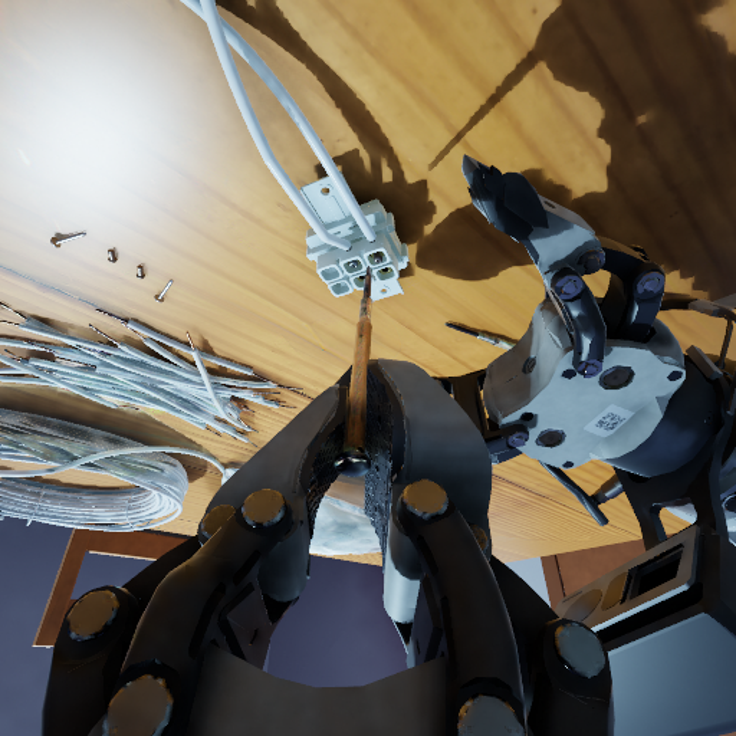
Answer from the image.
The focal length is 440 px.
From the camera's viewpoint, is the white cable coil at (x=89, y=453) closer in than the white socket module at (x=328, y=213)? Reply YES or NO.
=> NO
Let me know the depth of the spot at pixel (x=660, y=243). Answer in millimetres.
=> The camera is 229 mm from the spot at pixel (x=660, y=243).
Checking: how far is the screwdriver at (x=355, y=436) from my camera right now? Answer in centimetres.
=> I'd estimate 11.6 cm.
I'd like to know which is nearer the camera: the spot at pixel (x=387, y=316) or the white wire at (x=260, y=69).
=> The white wire at (x=260, y=69), by the look of it.
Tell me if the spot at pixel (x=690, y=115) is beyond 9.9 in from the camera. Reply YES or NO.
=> NO
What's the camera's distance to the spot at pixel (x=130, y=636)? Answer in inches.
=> The depth is 2.9 in.
